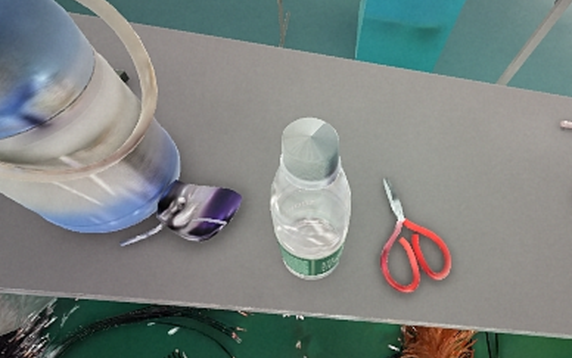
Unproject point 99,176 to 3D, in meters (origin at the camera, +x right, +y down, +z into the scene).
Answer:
(-0.135, 0.000, 0.282)

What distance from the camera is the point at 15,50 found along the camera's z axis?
0.206 metres

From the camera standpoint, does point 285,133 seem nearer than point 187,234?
Yes

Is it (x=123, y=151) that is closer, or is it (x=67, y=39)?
(x=67, y=39)

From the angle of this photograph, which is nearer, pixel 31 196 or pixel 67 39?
pixel 67 39

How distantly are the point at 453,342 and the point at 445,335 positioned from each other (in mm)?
27

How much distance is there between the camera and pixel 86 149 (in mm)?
261

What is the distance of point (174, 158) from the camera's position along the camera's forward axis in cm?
36.1

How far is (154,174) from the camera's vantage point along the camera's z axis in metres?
0.326

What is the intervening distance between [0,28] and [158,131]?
13.9 cm

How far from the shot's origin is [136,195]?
1.049 ft

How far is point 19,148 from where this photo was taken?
238 millimetres

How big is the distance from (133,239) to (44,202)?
0.255ft

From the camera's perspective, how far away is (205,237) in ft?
1.091

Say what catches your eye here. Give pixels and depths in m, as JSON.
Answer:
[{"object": "brown feather duster", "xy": [440, 345], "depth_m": 0.565}, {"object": "blue container", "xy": [123, 165], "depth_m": 0.292}, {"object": "clear water bottle", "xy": [319, 239], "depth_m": 0.207}]

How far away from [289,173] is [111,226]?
0.233 metres

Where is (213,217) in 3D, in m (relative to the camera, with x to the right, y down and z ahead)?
(-0.064, 0.041, 0.335)

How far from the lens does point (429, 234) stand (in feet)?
1.035
